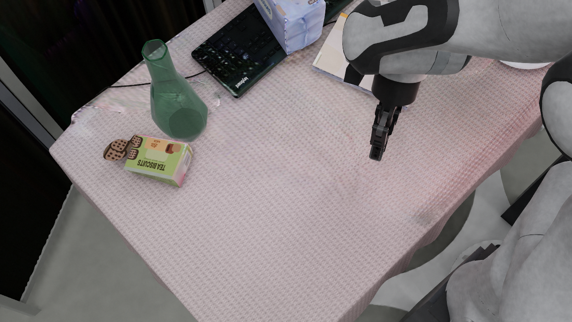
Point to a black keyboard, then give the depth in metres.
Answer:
[233, 52], 1.243 metres

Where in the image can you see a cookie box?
[174,160]

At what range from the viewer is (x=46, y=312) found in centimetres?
179.4

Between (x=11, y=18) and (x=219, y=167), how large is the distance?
0.545 m

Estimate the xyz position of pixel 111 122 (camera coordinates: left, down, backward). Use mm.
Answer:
(345, -77, -1205)

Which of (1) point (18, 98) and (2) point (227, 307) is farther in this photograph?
(1) point (18, 98)

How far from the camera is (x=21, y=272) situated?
1.663m

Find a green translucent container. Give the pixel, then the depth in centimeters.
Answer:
(181, 106), 105.8 centimeters

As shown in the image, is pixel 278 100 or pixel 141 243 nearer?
pixel 141 243

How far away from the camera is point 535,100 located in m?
1.202

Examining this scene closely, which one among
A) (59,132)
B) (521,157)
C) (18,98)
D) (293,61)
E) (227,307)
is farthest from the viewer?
(521,157)

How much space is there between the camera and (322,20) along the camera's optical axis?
47.44 inches

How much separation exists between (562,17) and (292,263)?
69.0cm

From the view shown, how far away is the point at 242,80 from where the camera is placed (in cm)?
121.5

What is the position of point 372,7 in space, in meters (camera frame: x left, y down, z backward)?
(-0.110, -0.197, -0.778)

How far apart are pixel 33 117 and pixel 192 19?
547 mm

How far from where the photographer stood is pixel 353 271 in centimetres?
108.2

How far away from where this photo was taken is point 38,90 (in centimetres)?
146.2

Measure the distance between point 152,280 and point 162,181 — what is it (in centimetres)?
77.0

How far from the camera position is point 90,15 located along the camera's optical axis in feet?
4.709
